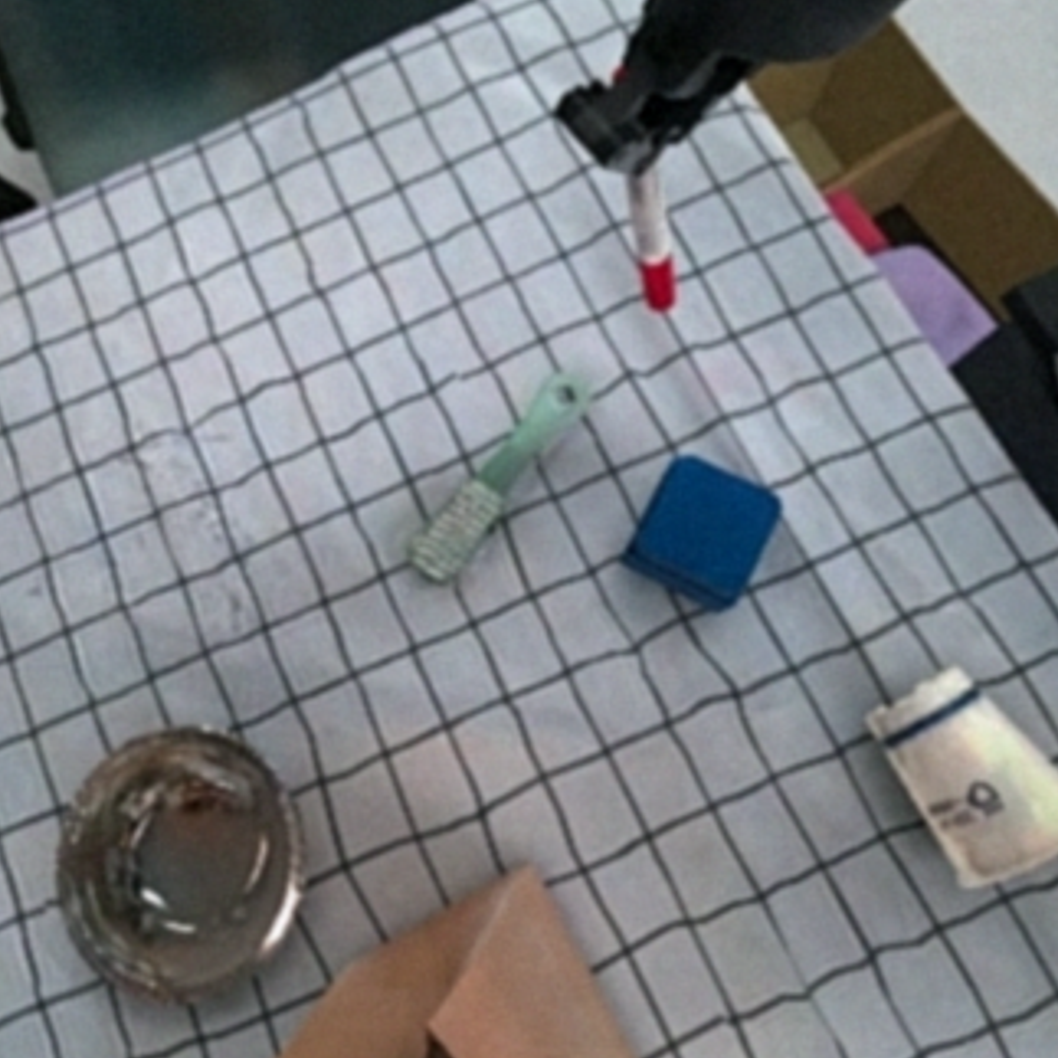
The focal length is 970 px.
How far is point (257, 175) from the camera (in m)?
0.682
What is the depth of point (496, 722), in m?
0.557
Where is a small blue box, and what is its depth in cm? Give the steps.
Position in the image: (689, 555)
Opposite edges: (674, 591), (732, 475)
Size in pixels = √((732 - 674)² + (591 - 475)²) = 130 px
Physical size ≈ 7.4 cm
Depth = focal length × physical size / size in pixels = 970 × 7.4 / 130 = 55.2 cm
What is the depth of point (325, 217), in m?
0.666
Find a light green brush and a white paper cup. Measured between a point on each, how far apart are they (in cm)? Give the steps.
Light green brush: at (542, 427), depth ≈ 60.3 cm
White paper cup: at (1017, 791), depth ≈ 46.0 cm
Difference across the image ≈ 26.5 cm
Depth difference = 60.3 - 46.0 = 14.3 cm
Straight-line distance = √(difference across the image² + depth difference²) = √(26.5² + 14.3²) = 30.1 cm
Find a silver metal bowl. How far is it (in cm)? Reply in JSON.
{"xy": [132, 866], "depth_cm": 55.2}
